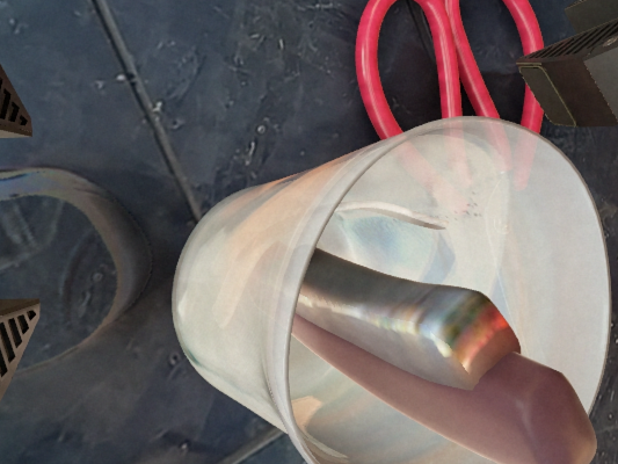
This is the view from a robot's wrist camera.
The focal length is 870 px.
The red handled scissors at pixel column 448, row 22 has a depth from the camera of 0.366m.
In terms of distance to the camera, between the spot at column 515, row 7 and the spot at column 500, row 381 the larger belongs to the spot at column 515, row 7.
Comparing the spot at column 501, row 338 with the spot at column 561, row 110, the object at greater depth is the spot at column 561, row 110.
